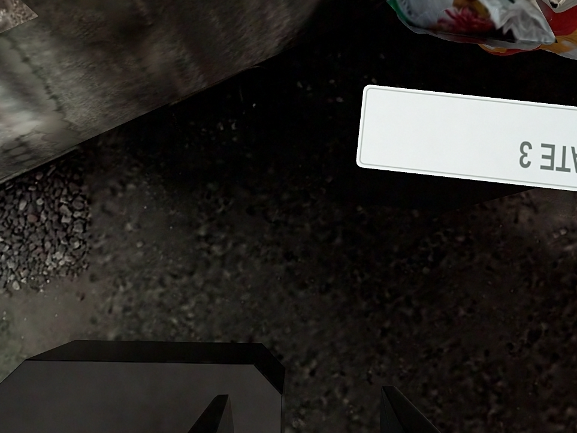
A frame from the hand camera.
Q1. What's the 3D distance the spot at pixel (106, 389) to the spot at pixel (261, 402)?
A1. 324 millimetres.

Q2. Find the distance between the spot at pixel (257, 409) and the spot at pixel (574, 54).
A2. 1115 millimetres.

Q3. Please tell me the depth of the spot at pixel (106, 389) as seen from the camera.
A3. 934 millimetres.

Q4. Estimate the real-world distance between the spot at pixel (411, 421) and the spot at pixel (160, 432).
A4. 974 millimetres.

